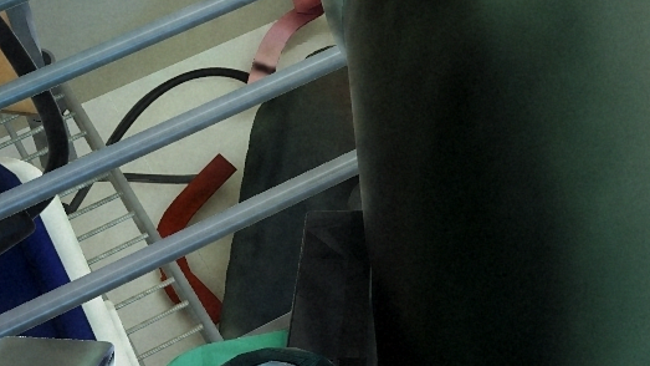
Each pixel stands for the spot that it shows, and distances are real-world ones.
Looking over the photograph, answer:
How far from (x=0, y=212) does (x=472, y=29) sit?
3.87 inches

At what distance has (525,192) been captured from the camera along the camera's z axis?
0.423 ft

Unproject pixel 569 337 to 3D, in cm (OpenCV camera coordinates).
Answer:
(2.0, 1.3, 12.1)

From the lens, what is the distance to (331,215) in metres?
0.163

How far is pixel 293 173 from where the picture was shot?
0.976 meters

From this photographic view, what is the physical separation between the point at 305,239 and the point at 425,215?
0.023 m

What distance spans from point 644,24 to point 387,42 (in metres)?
0.030

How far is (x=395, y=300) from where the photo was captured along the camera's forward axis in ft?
0.460

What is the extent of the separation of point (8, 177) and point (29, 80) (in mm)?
501

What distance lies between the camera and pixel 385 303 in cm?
14.3

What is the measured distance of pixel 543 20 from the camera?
0.135 m

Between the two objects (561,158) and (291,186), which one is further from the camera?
(291,186)

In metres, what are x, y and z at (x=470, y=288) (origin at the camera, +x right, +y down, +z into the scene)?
(0.013, 0.009, 0.130)

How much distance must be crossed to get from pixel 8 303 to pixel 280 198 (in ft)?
1.615

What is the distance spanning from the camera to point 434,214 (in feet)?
0.447

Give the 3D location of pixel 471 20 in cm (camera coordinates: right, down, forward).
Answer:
(1.4, -1.5, 14.0)

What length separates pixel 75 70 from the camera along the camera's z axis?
23.1 cm

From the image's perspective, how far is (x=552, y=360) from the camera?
0.122 metres

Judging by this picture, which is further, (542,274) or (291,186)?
(291,186)

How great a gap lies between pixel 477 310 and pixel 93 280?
0.089 m
